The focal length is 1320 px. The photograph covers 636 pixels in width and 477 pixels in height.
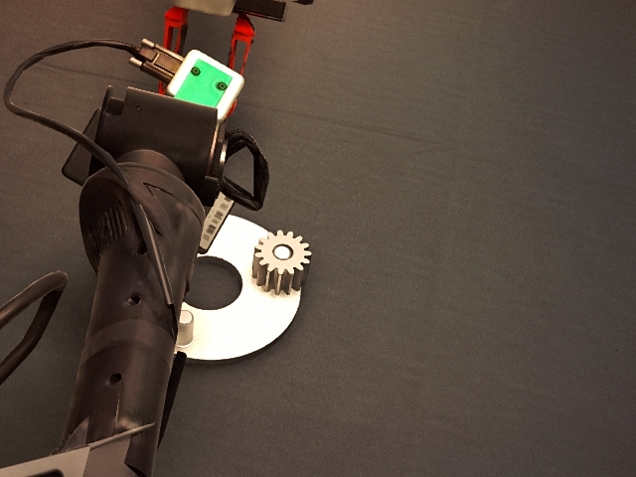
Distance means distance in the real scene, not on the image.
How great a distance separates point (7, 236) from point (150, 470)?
17.92 inches

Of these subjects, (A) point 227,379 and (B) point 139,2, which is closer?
(A) point 227,379

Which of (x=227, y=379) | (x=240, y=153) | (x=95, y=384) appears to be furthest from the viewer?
(x=240, y=153)

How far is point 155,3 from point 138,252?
0.586 m

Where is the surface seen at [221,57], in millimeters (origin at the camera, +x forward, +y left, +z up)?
(1142, 84, 157)

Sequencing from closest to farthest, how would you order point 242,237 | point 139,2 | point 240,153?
point 242,237 → point 240,153 → point 139,2

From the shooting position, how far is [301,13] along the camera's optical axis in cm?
119.2

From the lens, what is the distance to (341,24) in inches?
46.78

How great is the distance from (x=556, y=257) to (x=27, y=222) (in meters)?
0.410

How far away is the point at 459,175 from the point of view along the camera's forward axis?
1.085m

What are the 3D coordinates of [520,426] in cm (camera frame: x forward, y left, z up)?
(93.4, -14.2, -13.3)

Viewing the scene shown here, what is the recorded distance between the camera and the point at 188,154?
2.218 ft

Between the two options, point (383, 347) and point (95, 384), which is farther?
point (383, 347)

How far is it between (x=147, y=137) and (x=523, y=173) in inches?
19.42

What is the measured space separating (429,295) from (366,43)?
0.282 m

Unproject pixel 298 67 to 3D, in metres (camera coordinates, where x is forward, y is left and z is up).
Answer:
(1.146, 0.017, 0.149)

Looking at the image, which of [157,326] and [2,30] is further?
[2,30]

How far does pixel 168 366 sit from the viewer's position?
60.9 centimetres

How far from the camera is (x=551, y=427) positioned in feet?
3.071

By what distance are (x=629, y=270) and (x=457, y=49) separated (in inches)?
10.65

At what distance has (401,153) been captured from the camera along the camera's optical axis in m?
1.093

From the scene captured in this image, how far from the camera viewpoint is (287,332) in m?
0.962

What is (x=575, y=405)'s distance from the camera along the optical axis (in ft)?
3.119
